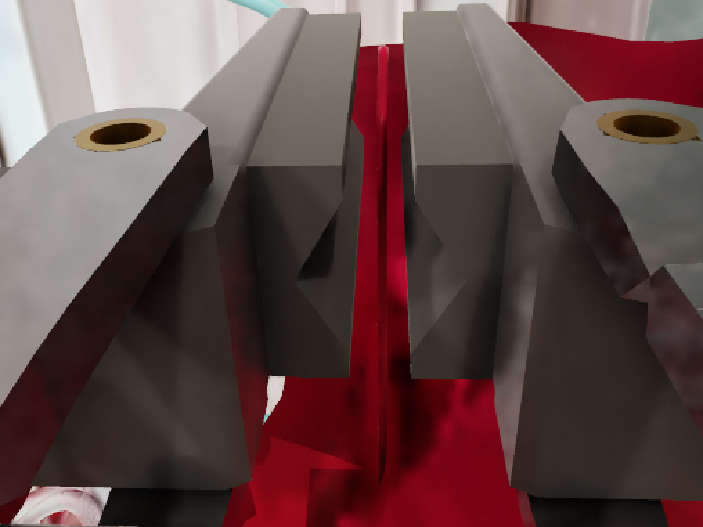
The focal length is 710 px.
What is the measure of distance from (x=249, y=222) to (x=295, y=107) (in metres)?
0.016

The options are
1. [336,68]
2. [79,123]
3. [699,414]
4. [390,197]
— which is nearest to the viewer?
[699,414]

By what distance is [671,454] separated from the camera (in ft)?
0.174

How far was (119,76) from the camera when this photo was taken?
435mm

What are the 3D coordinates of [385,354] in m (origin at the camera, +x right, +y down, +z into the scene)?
(0.006, 0.015, 0.117)

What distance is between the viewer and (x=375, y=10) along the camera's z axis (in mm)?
362

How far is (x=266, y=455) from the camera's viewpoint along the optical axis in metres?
0.130

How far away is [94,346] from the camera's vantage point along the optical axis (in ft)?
0.107

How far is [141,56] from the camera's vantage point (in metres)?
0.428

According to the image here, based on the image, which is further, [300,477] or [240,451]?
[300,477]

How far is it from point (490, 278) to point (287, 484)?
0.270 feet

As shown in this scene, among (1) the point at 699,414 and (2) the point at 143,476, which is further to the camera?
(2) the point at 143,476

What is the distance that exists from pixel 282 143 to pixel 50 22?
7.28 inches

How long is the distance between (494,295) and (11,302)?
0.041 m

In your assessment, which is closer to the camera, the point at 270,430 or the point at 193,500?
the point at 193,500

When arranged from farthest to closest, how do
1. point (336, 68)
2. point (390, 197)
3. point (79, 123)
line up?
point (390, 197), point (336, 68), point (79, 123)

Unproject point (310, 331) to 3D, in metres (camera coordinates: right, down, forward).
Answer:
(-0.004, 0.006, 0.065)

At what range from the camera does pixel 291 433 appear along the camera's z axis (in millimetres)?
130

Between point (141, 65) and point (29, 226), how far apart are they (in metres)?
0.426

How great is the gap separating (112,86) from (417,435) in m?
0.388

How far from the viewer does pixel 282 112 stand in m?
0.067

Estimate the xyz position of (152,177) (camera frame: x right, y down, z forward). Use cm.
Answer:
(-1.1, -0.5, 4.1)

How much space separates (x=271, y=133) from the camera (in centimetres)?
6.2
